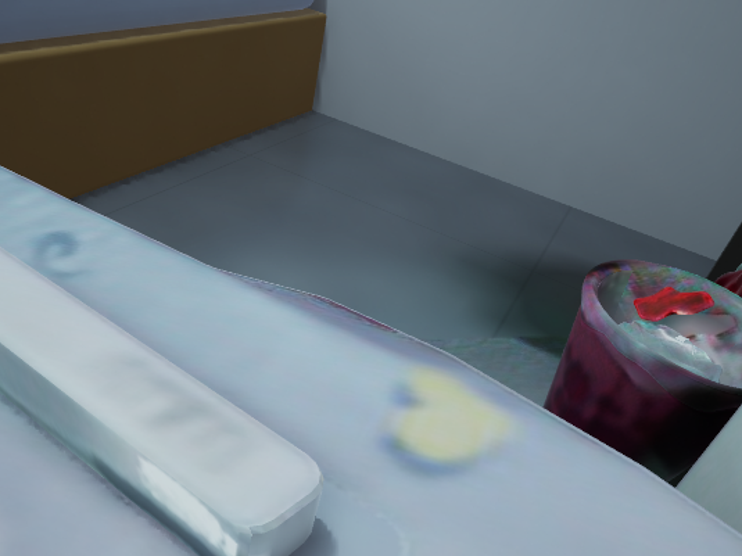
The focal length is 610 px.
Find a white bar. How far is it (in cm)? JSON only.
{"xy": [3, 305], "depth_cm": 19.4}
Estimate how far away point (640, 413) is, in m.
0.795
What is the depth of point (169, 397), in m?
0.178
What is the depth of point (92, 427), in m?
0.168
